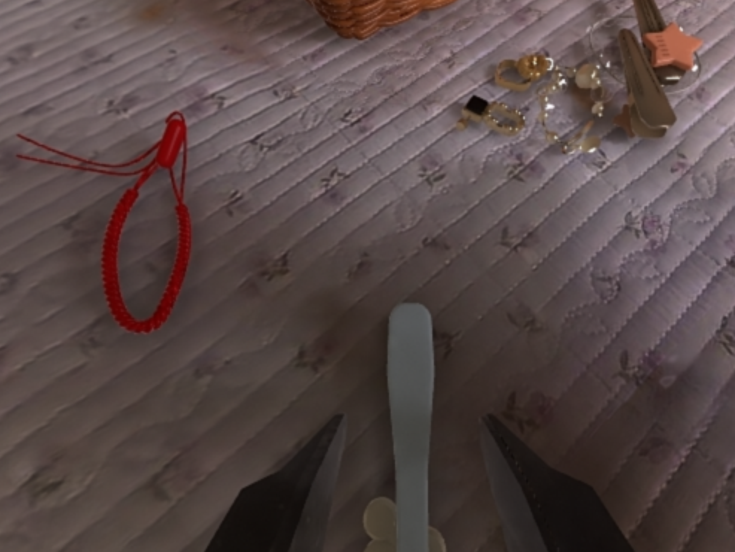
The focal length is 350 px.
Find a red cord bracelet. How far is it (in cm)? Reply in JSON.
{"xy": [109, 255], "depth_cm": 11.9}
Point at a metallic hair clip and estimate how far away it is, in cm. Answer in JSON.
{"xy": [649, 108], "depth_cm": 14.3}
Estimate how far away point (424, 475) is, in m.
0.093
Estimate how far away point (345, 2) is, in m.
0.150
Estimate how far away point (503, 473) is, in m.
0.073
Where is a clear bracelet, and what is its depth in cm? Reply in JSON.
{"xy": [589, 49], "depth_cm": 17.1}
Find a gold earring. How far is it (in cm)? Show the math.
Location: (534, 60)
Edges: (495, 79), (548, 68)
Apparent size = √((548 - 495)² + (79 - 68)²) = 54 px
Real size ≈ 2.5 cm
Depth = focal length × real size / apparent size = 350 × 2.5 / 54 = 16.2 cm
